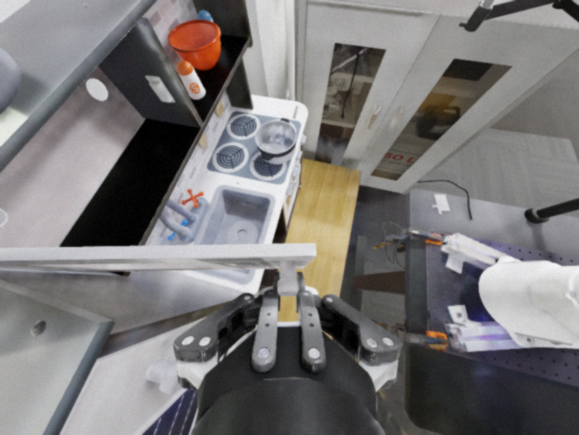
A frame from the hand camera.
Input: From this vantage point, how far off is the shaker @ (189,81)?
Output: 346mm.
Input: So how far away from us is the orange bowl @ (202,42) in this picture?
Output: 413mm.
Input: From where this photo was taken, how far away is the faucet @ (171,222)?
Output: 344mm.
